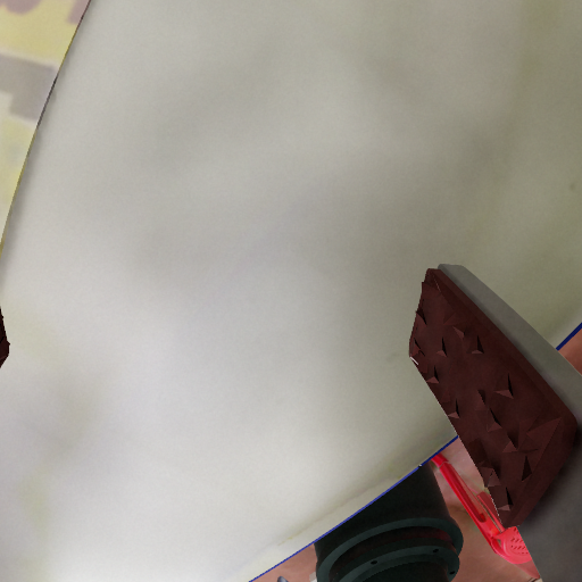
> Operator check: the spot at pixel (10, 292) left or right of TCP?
left
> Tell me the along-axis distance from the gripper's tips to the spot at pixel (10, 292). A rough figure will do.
~5 centimetres
